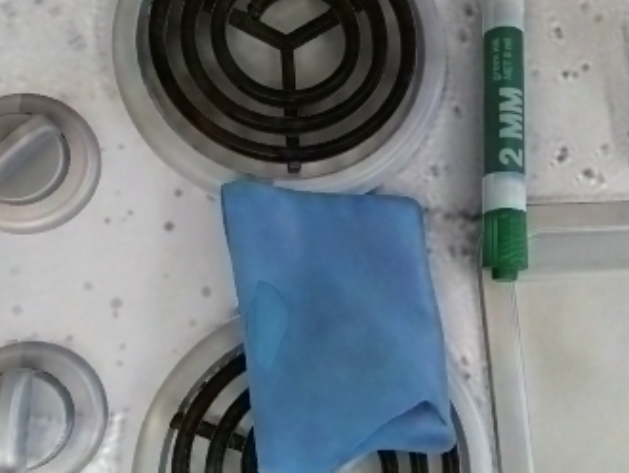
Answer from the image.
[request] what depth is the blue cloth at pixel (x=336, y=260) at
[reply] 23 cm, roughly.
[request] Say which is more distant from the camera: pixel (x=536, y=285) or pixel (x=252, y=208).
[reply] Probably pixel (x=536, y=285).
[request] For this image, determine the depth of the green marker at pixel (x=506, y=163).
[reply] 24 cm or so.
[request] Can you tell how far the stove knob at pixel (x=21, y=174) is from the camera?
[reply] It's about 23 cm away.
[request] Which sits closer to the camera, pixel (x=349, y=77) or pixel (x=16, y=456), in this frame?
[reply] It's pixel (x=16, y=456).
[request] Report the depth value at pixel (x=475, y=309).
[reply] Looks like 25 cm.
